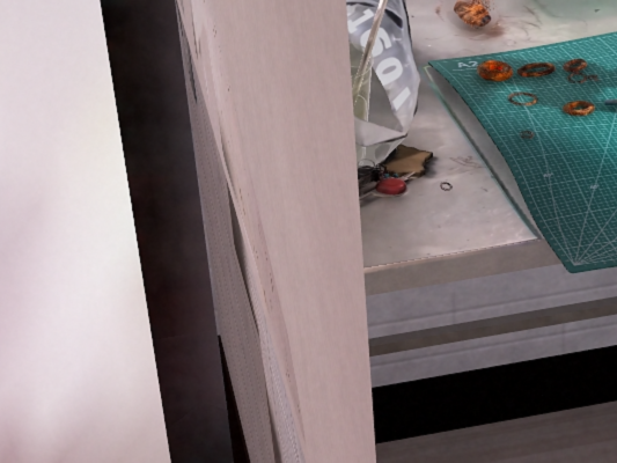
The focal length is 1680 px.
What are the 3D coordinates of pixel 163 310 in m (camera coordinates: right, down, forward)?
(-0.213, 0.117, 2.479)

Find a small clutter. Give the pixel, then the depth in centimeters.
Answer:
[368, 181], 180.2 centimeters

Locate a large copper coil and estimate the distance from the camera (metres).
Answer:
[496, 73], 1.954 metres

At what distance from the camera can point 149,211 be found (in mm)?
2384

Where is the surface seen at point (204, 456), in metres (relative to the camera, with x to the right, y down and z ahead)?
(-0.163, 0.353, 2.642)

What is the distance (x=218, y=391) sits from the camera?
257.8 centimetres

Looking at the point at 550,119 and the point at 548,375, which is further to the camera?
the point at 548,375

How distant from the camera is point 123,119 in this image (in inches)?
90.48

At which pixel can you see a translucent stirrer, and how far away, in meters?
(368, 51), 1.797 meters

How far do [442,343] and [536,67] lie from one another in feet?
2.002

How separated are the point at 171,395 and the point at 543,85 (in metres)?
0.885

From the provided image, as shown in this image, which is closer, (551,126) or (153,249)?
(551,126)

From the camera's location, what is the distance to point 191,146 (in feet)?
7.677

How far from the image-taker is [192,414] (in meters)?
2.593

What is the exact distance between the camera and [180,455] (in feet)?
8.634

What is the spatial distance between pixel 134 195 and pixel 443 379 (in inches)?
23.48

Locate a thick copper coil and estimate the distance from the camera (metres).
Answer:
[585, 104], 1.897 metres

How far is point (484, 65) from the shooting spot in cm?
197.5

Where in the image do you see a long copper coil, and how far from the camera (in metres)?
[520, 72], 1.973 metres

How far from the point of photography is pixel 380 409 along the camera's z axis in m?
2.634

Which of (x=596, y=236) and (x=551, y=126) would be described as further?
(x=551, y=126)

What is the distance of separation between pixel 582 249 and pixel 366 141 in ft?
0.865
